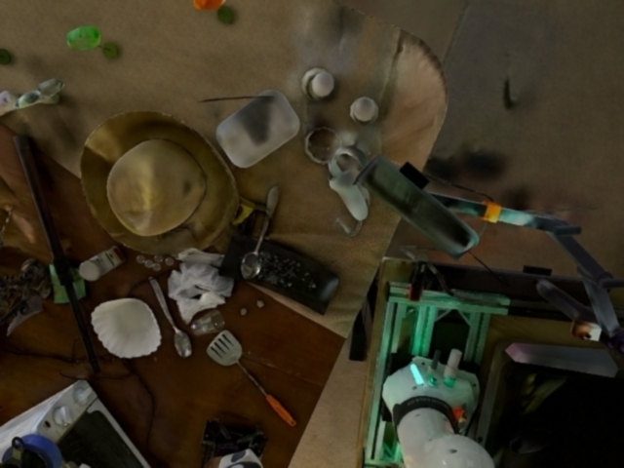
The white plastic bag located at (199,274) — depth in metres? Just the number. 0.954
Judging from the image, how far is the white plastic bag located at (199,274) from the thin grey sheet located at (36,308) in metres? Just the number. 0.419
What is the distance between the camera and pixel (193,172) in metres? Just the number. 0.844
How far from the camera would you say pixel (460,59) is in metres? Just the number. 1.567
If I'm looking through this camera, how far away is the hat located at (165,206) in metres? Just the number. 0.806
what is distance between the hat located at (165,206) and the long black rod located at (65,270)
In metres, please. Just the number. 0.339
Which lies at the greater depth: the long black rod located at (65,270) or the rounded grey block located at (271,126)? long black rod
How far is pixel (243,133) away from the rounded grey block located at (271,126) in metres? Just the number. 0.057
